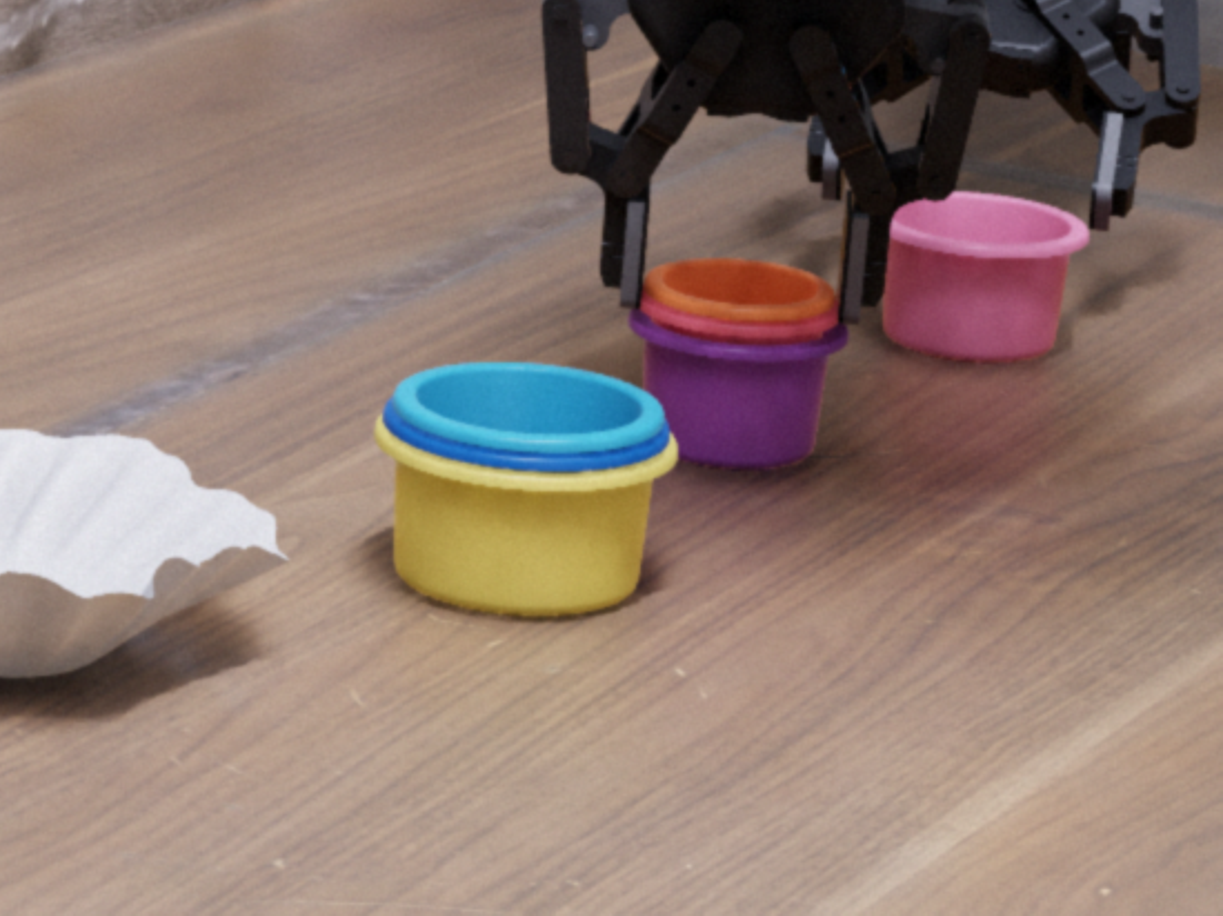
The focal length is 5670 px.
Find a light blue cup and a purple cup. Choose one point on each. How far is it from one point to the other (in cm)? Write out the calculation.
Light blue cup: at (519, 414), depth ≈ 166.1 cm
Purple cup: at (781, 401), depth ≈ 175.1 cm
Difference in the image plane ≈ 8.3 cm
Depth difference = 175.1 - 166.1 = 9.0 cm
Total distance = √(difference in the image plane² + depth difference²) = √(8.3² + 9.0²) = 12.2 cm
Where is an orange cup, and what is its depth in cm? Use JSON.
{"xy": [728, 290], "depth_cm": 179.1}
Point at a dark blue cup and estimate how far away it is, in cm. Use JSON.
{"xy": [490, 454], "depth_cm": 159.1}
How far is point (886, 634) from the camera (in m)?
1.620
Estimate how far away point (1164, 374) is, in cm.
189.6
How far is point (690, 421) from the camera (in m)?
1.755
